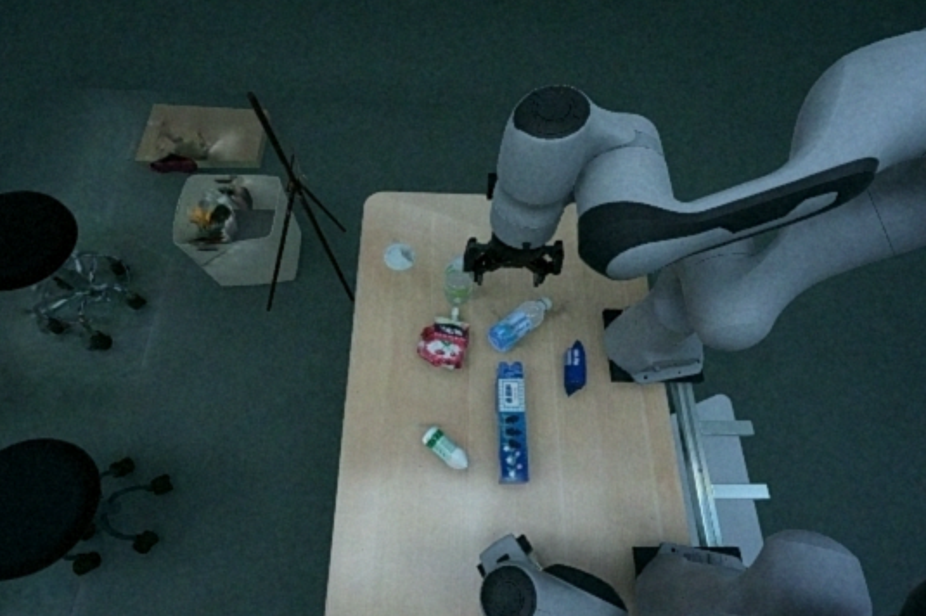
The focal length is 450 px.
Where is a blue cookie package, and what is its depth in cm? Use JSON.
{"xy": [511, 416], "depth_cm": 91.1}
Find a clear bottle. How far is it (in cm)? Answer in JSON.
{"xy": [508, 329], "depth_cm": 97.2}
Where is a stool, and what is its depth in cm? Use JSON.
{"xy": [14, 231], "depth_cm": 126.1}
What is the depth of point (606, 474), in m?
0.925
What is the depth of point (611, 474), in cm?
92.5
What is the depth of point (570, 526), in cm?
88.4
